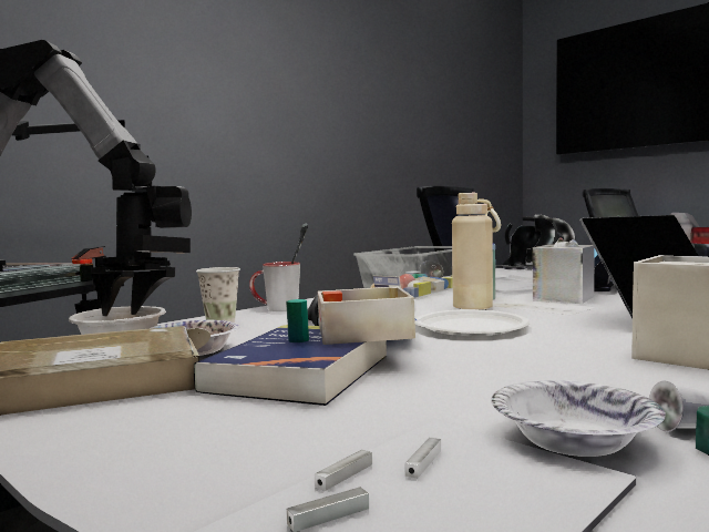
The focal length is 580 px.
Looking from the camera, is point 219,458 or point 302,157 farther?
point 302,157

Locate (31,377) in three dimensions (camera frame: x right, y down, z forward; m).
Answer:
(-0.381, 0.132, 0.684)

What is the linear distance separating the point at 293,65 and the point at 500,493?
2574mm

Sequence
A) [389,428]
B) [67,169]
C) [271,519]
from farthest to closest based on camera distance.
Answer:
[67,169] → [389,428] → [271,519]

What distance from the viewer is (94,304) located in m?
1.31

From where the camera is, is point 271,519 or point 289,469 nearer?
point 271,519

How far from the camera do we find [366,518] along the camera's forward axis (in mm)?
418

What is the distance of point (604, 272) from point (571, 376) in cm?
85.1

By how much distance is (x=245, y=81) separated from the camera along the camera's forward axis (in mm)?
2559

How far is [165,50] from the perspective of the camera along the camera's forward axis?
230.3 centimetres

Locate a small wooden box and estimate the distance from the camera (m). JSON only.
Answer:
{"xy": [394, 323], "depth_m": 0.811}

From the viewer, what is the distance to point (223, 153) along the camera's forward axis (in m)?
2.50

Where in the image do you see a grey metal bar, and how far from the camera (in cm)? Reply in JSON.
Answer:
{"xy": [300, 513], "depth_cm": 40.3}

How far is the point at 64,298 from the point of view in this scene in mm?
2093

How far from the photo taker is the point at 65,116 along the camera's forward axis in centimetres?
206.5

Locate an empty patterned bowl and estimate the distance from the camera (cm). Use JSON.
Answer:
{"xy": [597, 433], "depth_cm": 48.4}

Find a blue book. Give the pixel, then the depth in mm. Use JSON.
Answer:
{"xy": [223, 372], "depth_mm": 727}

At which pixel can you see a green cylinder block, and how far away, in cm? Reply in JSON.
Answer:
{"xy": [294, 308], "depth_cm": 81.9}

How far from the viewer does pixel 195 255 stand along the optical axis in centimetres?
243.7

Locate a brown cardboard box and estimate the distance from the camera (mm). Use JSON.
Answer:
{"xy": [50, 359], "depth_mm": 716}

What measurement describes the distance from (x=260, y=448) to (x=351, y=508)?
168 mm

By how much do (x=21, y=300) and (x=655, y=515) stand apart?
1011 millimetres

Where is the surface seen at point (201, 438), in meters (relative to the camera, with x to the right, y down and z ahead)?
(-0.157, 0.177, 0.594)
